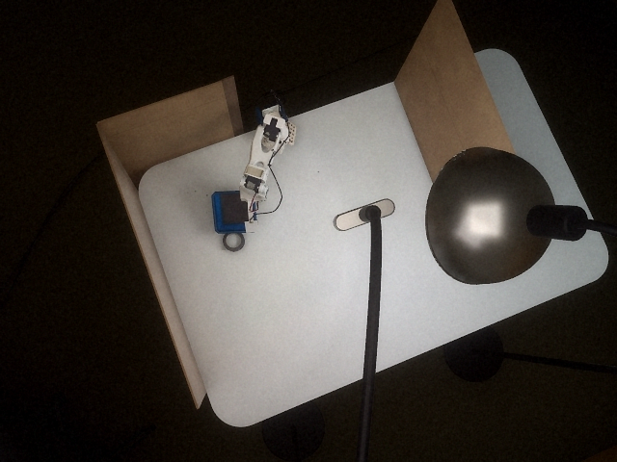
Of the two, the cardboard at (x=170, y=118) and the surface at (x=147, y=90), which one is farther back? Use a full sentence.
Of the cardboard at (x=170, y=118) and the surface at (x=147, y=90), the one with the larger depth is the surface at (x=147, y=90).
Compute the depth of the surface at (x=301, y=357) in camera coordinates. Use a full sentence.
The surface at (x=301, y=357) is at a depth of 1.40 m.
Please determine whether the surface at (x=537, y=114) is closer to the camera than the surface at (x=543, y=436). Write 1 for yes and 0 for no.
1
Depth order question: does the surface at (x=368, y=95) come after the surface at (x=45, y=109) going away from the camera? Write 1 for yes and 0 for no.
0
